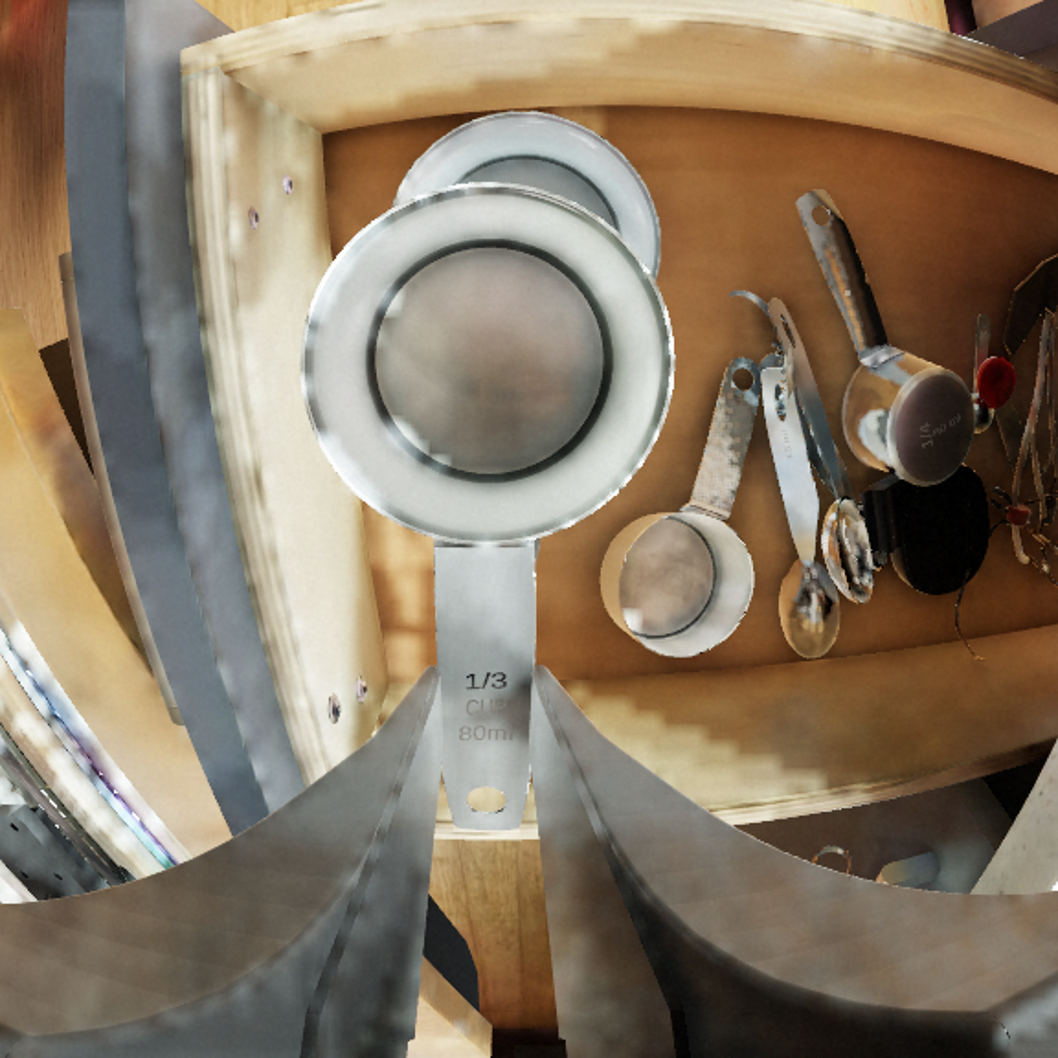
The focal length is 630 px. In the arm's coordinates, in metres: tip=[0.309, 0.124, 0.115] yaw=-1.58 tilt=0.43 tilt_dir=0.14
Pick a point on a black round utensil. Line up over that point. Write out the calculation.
Black round utensil: at (930, 564)
Spot straight below the gripper: (501, 511)
Error right in the picture ≈ 0.197 m
Error up in the picture ≈ -0.029 m
Picture right, in the arm's axes = (cos(yaw), sin(yaw)) = (cos(-1.58), sin(-1.58)) = (-0.009, -1.000)
Picture up, in the arm's axes = (-sin(yaw), cos(yaw)) = (1.000, -0.009)
Move = error right · picture right + error up · picture up = 0.197 · (-0.009, -1.000) + (-0.029) · (1.000, -0.009) = (-0.031, -0.197) m
Target = tip + move = (0.309, 0.124) + (-0.031, -0.197) = (0.278, -0.073) m
Length of the move = √((-0.031)² + (-0.197)²) = 0.199 m
Lined up before the move (within 0.02 m)? 0.199 ≥ 0.02, so no
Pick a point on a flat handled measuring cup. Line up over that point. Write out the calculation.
Flat handled measuring cup: at (680, 557)
Spot straight below the gripper: (501, 511)
Error right in the picture ≈ 0.074 m
Error up in the picture ≈ -0.032 m
Picture right, in the arm's axes = (cos(yaw), sin(yaw)) = (cos(-1.58), sin(-1.58)) = (-0.009, -1.000)
Picture up, in the arm's axes = (-sin(yaw), cos(yaw)) = (1.000, -0.009)
Move = error right · picture right + error up · picture up = 0.074 · (-0.009, -1.000) + (-0.032) · (1.000, -0.009) = (-0.033, -0.074) m
Target = tip + move = (0.309, 0.124) + (-0.033, -0.074) = (0.276, 0.050) m
Length of the move = √((-0.033)² + (-0.074)²) = 0.081 m
Lined up before the move (within 0.02 m)? 0.081 ≥ 0.02, so no
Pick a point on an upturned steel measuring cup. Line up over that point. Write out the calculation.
Upturned steel measuring cup: at (934, 423)
Spot straight below the gripper: (501, 511)
Error right in the picture ≈ 0.167 m
Error up in the picture ≈ 0.039 m
Picture right, in the arm's axes = (cos(yaw), sin(yaw)) = (cos(-1.58), sin(-1.58)) = (-0.009, -1.000)
Picture up, in the arm's axes = (-sin(yaw), cos(yaw)) = (1.000, -0.009)
Move = error right · picture right + error up · picture up = 0.167 · (-0.009, -1.000) + 0.039 · (1.000, -0.009) = (0.037, -0.167) m
Target = tip + move = (0.309, 0.124) + (0.037, -0.167) = (0.346, -0.043) m
Length of the move = √(0.037² + (-0.167)²) = 0.171 m
Lined up before the move (within 0.02 m)? 0.171 ≥ 0.02, so no
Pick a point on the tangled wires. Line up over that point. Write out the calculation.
Tangled wires: at (1020, 517)
Spot straight below the gripper: (501, 511)
Error right in the picture ≈ 0.246 m
Error up in the picture ≈ -0.003 m
Picture right, in the arm's axes = (cos(yaw), sin(yaw)) = (cos(-1.58), sin(-1.58)) = (-0.009, -1.000)
Picture up, in the arm's axes = (-sin(yaw), cos(yaw)) = (1.000, -0.009)
Move = error right · picture right + error up · picture up = 0.246 · (-0.009, -1.000) + (-0.003) · (1.000, -0.009) = (-0.005, -0.246) m
Target = tip + move = (0.309, 0.124) + (-0.005, -0.246) = (0.304, -0.122) m
Length of the move = √((-0.005)² + (-0.246)²) = 0.246 m
Lined up before the move (within 0.02 m)? 0.246 ≥ 0.02, so no
